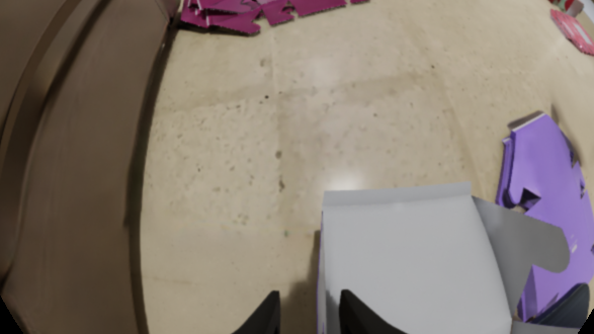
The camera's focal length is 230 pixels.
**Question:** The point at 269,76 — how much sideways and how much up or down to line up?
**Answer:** 6.6 centimeters to the left, then 15.1 centimeters up.

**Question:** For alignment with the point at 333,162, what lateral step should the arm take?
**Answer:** 4.9 centimeters to the right.

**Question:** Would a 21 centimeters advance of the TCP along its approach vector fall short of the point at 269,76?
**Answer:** Yes.

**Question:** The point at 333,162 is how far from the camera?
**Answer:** 37.1 centimeters.

